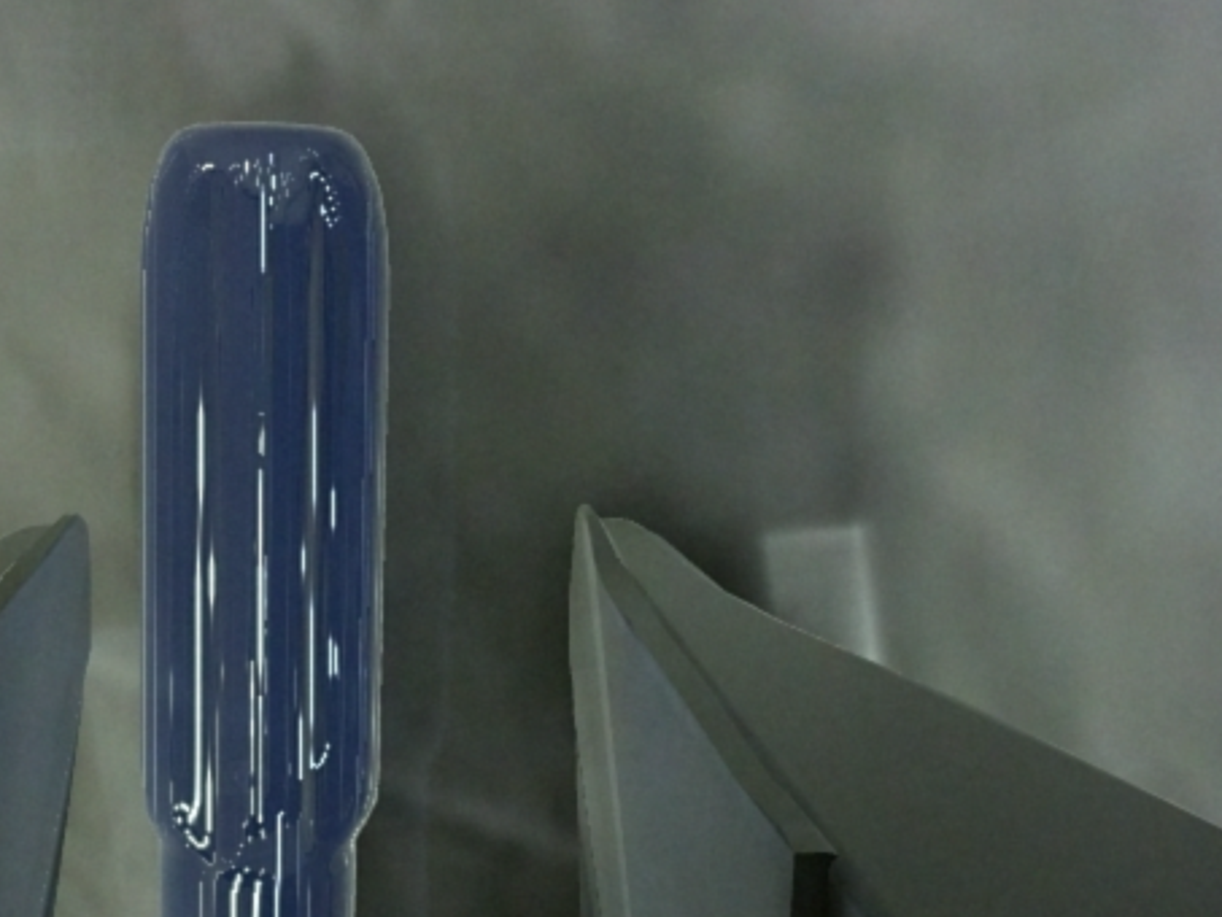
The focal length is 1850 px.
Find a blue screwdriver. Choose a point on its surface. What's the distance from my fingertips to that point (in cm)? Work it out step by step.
Where the fingertips would meet: at (323, 724), depth ≈ 15.1 cm
Blue screwdriver: at (268, 327), depth ≈ 13.9 cm
Forward = object depth − fingertip depth = 13.9 − 15.1 = -1.2 cm
Right of the fingertips ≈ -0.4 cm
Down from the fingertips ≈ -3.2 cm
Straight-line distance = √(forward² + right² + down²) = √((-1.2)² + (-0.4)² + (-3.2)²) = 3.4 cm
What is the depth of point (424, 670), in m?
0.160
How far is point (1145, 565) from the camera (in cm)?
13.9
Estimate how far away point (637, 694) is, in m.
0.117
